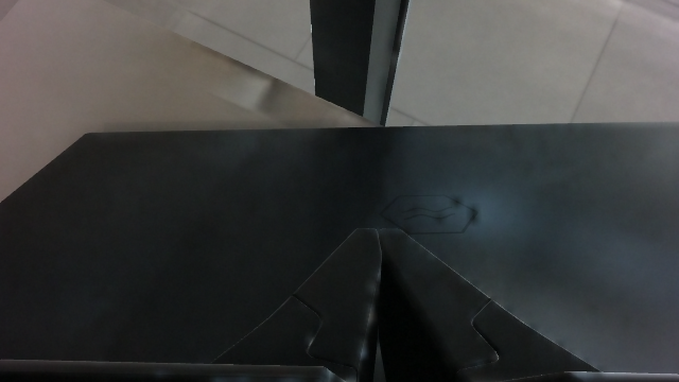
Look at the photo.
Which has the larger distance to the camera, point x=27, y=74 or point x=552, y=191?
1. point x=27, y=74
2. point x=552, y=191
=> 1
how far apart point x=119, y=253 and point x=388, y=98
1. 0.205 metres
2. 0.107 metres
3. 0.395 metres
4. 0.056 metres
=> 3
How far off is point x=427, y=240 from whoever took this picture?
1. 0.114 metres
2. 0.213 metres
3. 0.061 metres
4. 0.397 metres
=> 2
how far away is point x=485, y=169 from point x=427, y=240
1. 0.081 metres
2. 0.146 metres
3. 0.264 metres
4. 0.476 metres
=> 1
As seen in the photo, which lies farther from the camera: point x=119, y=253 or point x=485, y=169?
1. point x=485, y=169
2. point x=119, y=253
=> 1
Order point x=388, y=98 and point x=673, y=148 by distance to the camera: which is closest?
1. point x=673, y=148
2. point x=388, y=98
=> 1
